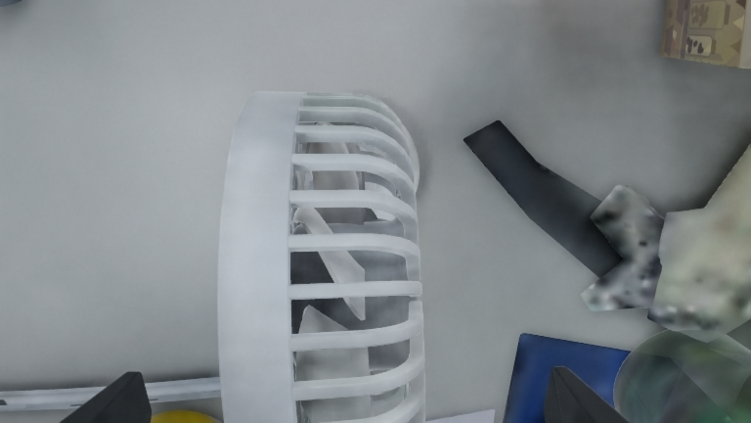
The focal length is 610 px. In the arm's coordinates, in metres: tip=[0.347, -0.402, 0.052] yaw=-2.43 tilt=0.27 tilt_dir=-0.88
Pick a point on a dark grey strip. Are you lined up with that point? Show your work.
Dark grey strip: pixel (587, 245)
Spot straight below the gripper: (347, 361)
Error right in the image ~ 0.121 m
Error up in the image ~ -0.031 m (measured parallel to the ground, though from here the point appears above the landing spot)
Image right, in the arm's axes = (cos(yaw), sin(yaw)) = (cos(-2.43), sin(-2.43)) = (-0.757, -0.653)
Image up, in the arm's axes = (-sin(yaw), cos(yaw)) = (0.653, -0.757)
Move = error right * image right + error up * image up = 0.121 * (-0.757, -0.653) + (-0.031) * (0.653, -0.757) = (-0.112, -0.056) m
New position = tip + move = (0.347, -0.402) + (-0.112, -0.056) = (0.235, -0.458) m
Distance to move = sqrt((-0.112)**2 + (-0.056)**2) = 0.125 m
Lined up (within 0.02 m)? 0.125 >= 0.02, so no
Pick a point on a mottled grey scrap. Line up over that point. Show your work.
Mottled grey scrap: pixel (630, 211)
Spot straight below the gripper: (347, 361)
Error right in the image ~ 0.141 m
Error up in the image ~ -0.012 m (measured parallel to the ground, though from here the point appears above the landing spot)
Image right, in the arm's axes = (cos(yaw), sin(yaw)) = (cos(-2.43), sin(-2.43)) = (-0.757, -0.653)
Image up, in the arm's axes = (-sin(yaw), cos(yaw)) = (0.653, -0.757)
Move = error right * image right + error up * image up = 0.141 * (-0.757, -0.653) + (-0.012) * (0.653, -0.757) = (-0.115, -0.083) m
New position = tip + move = (0.347, -0.402) + (-0.115, -0.083) = (0.232, -0.485) m
Distance to move = sqrt((-0.115)**2 + (-0.083)**2) = 0.142 m
Lined up before moving (within 0.02 m)? 0.142 >= 0.02, so no
